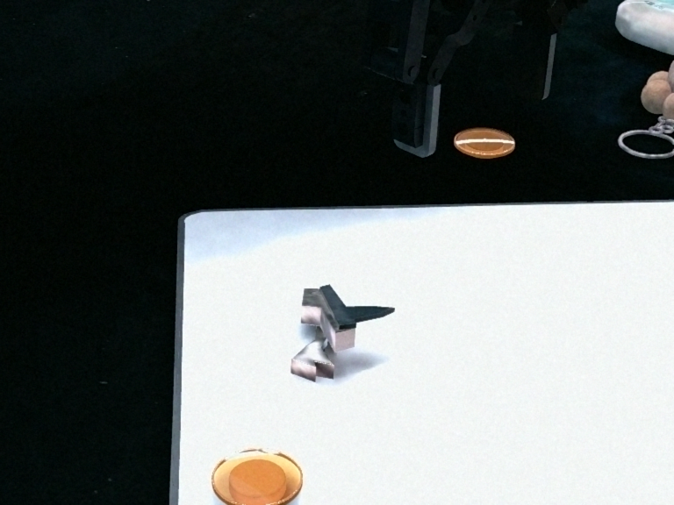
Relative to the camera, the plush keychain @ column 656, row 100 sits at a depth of 73.8 centimetres.
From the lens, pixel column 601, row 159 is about 70.0 centimetres away.
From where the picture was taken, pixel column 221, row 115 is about 73.5 centimetres away.
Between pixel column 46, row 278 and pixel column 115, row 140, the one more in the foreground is pixel column 46, row 278.
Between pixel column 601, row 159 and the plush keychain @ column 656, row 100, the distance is 6.3 centimetres.
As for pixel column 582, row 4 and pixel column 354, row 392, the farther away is pixel column 582, row 4.
